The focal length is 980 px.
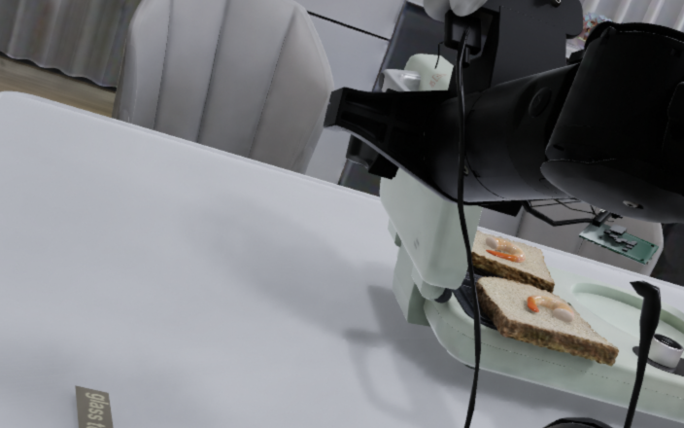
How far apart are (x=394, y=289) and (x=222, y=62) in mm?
1285

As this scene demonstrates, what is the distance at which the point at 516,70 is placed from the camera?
479 mm

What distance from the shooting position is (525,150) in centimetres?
41.6

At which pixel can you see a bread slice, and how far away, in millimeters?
(508,305), 869 millimeters

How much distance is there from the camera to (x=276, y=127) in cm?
217.8

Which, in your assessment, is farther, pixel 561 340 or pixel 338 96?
pixel 561 340

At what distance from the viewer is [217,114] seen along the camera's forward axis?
2162mm

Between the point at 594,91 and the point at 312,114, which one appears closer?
the point at 594,91

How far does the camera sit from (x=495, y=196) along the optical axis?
474 millimetres

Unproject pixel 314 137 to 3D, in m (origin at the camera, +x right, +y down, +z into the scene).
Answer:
(-0.060, -0.166, 2.147)

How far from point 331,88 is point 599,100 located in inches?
70.59

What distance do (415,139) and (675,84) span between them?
16.9 centimetres

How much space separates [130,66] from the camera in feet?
6.36

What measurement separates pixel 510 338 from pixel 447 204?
0.448 feet

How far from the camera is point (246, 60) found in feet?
7.14

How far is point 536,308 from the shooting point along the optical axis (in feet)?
2.85

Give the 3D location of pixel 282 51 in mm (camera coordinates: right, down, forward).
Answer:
(-133, -361, 2187)

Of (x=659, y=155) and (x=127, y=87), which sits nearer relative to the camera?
(x=659, y=155)

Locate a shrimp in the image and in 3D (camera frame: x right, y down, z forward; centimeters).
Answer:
[564, 309], at (19.9, 8.5, 87.7)
